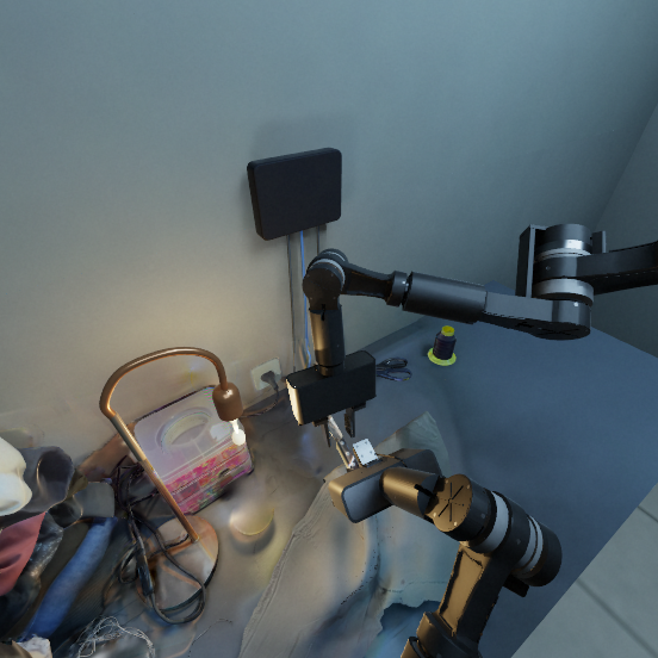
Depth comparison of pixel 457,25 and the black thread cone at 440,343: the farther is the black thread cone at 440,343.
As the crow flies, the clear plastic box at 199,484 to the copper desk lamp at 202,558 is 12.2cm.
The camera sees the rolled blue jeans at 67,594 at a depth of 49.4cm.
